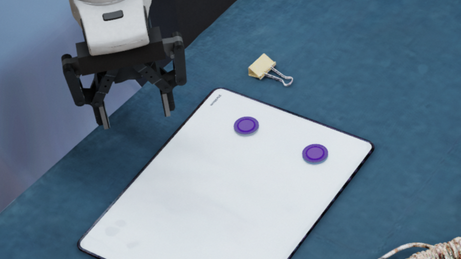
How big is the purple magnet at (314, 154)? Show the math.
Physical size ≈ 3.0 cm
Endpoints: (302, 154), (327, 154)
Size in the image = 327 - 302 = 25 px
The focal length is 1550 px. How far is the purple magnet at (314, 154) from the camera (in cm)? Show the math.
Distance = focal length * physical size / size in the image = 1550 * 3.0 / 25 = 186.0 cm
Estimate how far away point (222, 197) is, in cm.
180.3
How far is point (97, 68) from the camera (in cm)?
163.3
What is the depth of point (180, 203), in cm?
180.2
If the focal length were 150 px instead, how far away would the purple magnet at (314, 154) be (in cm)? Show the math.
Distance = focal length * physical size / size in the image = 150 * 3.0 / 25 = 18.0 cm
